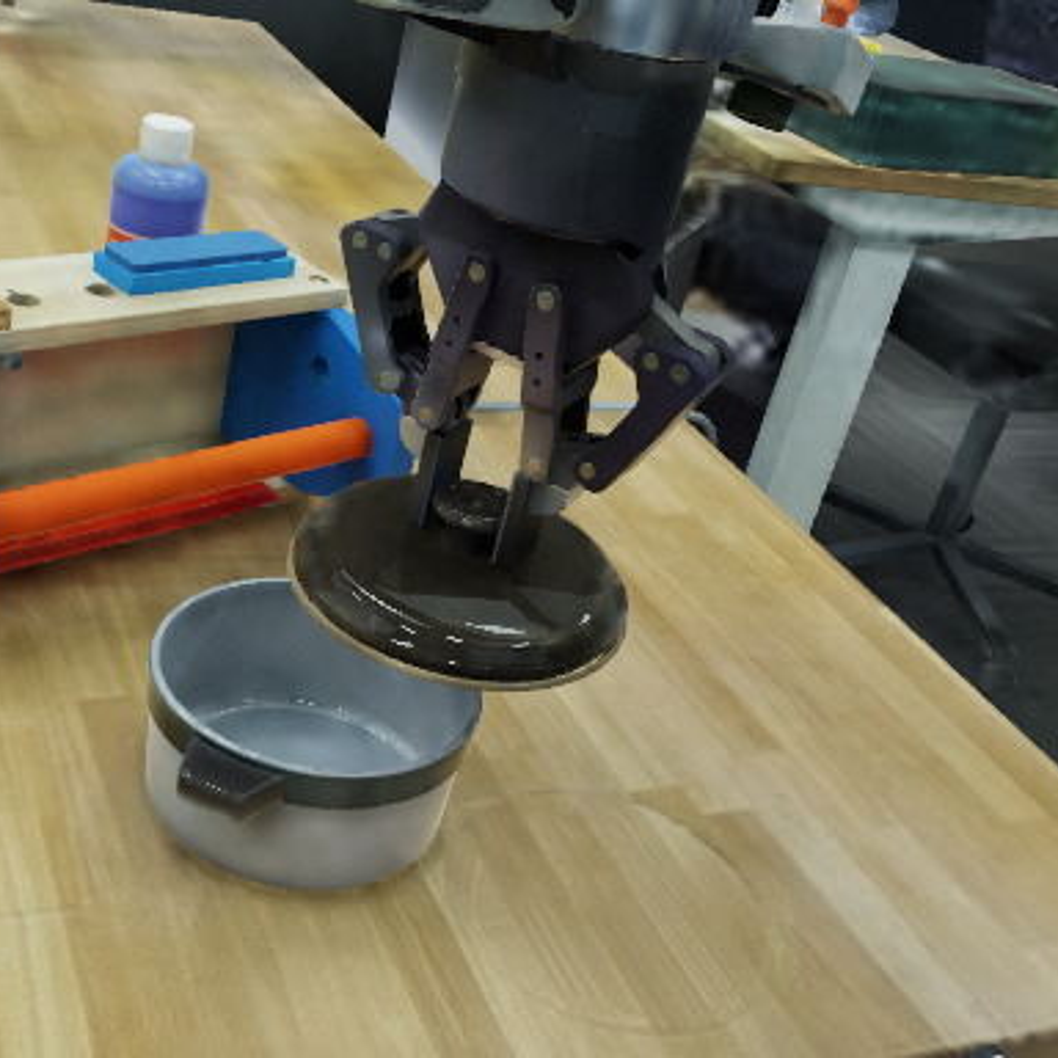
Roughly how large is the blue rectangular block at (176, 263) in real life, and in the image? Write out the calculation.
Real size ≈ 9.4 cm
Endpoints: (96, 272), (286, 251)
Apparent size = √((286 - 96)² + (272 - 251)²) = 191 px
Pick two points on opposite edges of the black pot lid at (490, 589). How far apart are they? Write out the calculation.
Real size ≈ 12.1 cm
Endpoints: (292, 540), (627, 624)
Apparent size = √((627 - 292)² + (624 - 540)²) = 345 px
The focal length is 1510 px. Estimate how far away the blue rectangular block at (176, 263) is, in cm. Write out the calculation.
Depth = focal length × real size / apparent size = 1510 × 9.4 / 191 = 74.3 cm
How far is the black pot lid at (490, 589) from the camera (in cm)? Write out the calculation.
Depth = focal length × real size / apparent size = 1510 × 12.1 / 345 = 53.0 cm
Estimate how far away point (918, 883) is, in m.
0.621
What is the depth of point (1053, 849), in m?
0.661
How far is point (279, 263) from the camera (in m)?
0.729
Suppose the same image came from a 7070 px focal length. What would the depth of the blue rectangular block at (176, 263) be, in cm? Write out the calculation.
Depth = focal length × real size / apparent size = 7070 × 9.4 / 191 = 347.9 cm
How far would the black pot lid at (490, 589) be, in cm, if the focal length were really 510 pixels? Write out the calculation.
Depth = focal length × real size / apparent size = 510 × 12.1 / 345 = 17.9 cm
